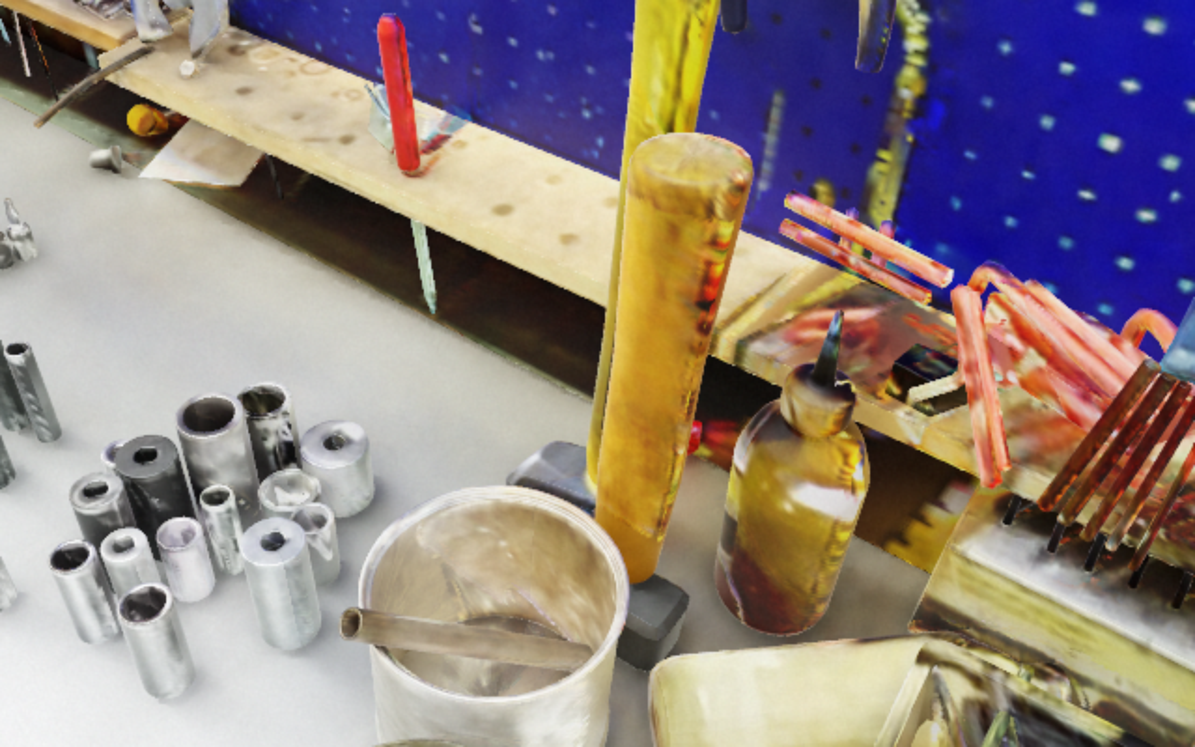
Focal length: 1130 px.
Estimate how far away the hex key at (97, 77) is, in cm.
70.8
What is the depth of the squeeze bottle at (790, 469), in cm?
47.6
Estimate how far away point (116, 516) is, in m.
0.50
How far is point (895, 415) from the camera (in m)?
0.50
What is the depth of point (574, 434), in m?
0.63
